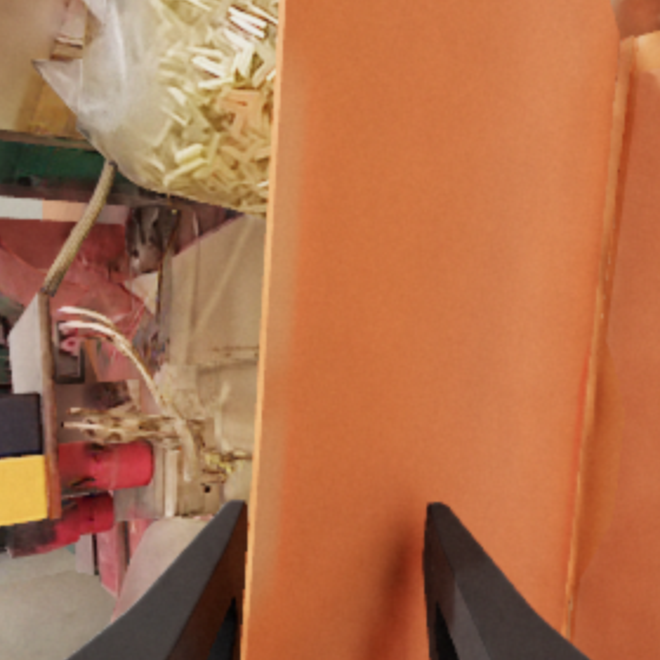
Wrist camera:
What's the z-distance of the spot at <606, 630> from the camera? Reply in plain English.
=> Measured from the camera, the spot at <606, 630> is 28 cm away.
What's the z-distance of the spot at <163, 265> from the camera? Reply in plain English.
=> Measured from the camera, the spot at <163, 265> is 81 cm away.
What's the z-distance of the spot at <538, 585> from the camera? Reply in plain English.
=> Measured from the camera, the spot at <538, 585> is 23 cm away.
